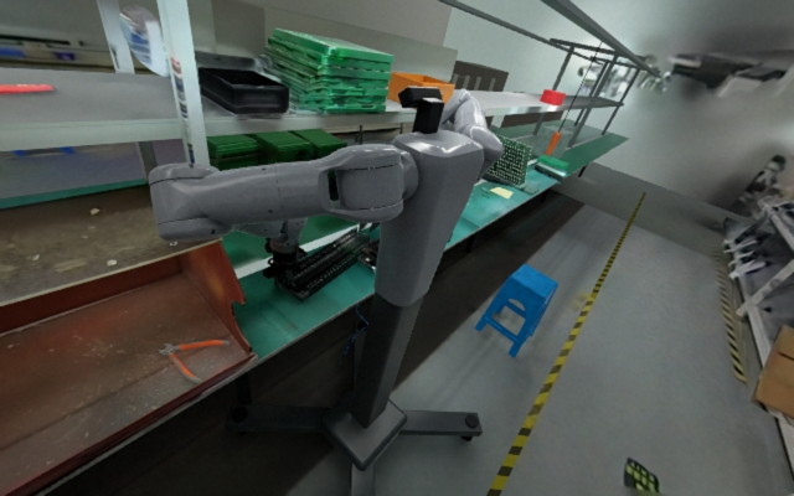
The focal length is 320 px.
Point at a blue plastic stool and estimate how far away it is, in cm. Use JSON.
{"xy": [531, 284], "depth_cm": 175.8}
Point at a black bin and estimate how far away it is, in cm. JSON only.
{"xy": [235, 101], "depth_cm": 75.7}
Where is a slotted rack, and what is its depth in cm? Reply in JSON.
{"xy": [328, 265], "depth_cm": 108.0}
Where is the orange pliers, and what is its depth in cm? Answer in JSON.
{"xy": [181, 368], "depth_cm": 70.3}
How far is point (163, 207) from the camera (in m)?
0.455
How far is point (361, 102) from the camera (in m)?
1.061
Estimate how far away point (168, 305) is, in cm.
84.6
